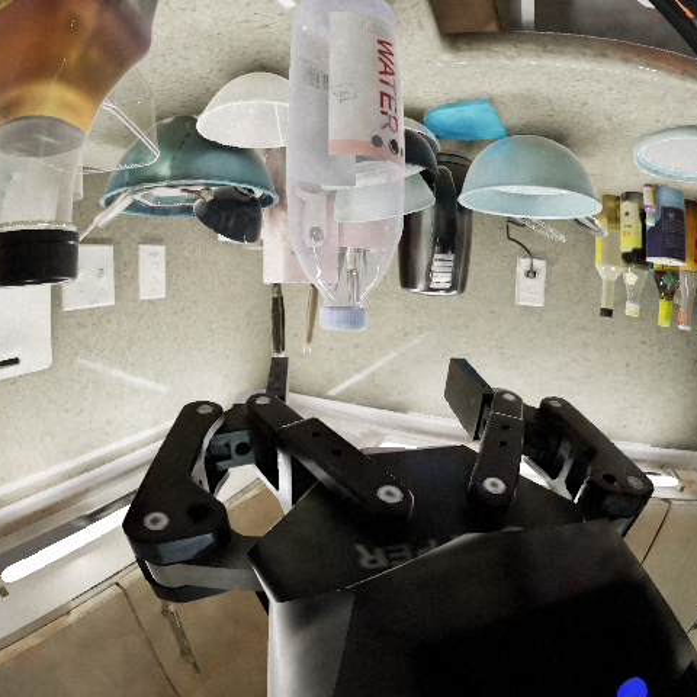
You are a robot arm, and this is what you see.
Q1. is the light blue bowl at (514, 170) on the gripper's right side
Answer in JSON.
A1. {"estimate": true}

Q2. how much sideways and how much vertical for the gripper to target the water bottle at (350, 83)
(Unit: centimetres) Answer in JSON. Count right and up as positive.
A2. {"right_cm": -0.1, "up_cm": 15.7}

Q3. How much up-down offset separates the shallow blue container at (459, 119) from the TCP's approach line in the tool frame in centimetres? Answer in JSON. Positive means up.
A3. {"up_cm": 20.7}

